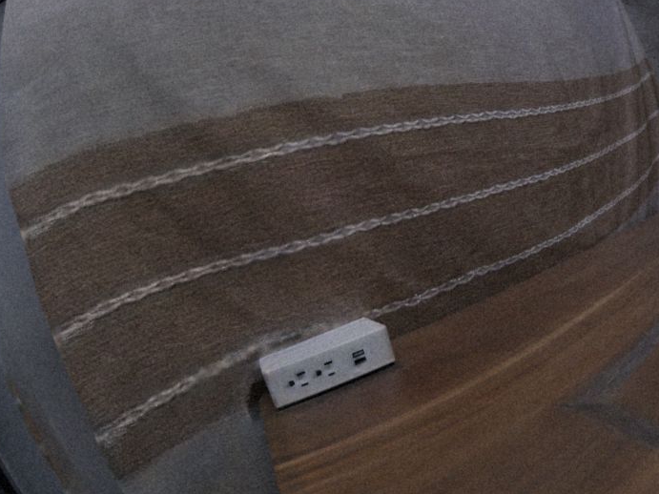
Prompt: In the real world, how long is the white power outlet box? Roughly is fine.
Response: Approximately 14cm.

